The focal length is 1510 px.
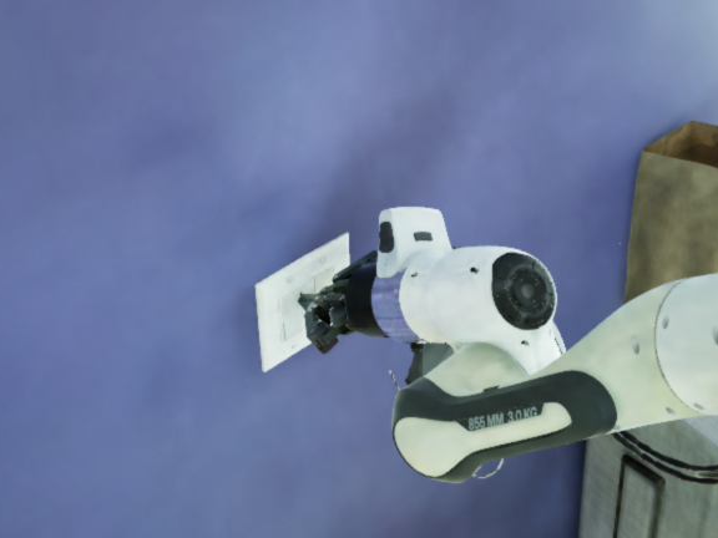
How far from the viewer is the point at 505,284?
131.7 centimetres

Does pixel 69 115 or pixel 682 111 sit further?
pixel 682 111

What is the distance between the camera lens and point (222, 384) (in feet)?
5.319

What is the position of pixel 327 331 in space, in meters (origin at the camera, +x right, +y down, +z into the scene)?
(-0.032, 0.063, 1.519)

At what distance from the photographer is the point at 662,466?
4.978 ft

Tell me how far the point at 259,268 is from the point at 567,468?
2.973 ft

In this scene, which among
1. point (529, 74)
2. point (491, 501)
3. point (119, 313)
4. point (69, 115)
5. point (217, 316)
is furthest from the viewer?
point (491, 501)

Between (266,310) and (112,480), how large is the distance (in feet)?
0.786

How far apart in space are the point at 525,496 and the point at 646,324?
3.668 feet

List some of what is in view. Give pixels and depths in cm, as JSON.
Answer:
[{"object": "light switch", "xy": [268, 333], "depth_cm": 161.5}, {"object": "rocker", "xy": [288, 306], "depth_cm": 161.4}]

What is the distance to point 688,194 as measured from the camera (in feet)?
6.353

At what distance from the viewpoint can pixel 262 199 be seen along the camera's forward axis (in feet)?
4.954

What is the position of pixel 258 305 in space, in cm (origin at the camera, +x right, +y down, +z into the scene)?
(-10.5, 3.9, 158.5)

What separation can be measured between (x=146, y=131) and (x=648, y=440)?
1052 mm

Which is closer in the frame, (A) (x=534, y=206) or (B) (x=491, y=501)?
(A) (x=534, y=206)

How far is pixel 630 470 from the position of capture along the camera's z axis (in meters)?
2.216

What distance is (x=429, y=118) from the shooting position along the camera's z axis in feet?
5.327

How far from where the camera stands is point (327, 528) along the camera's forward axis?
1.920m
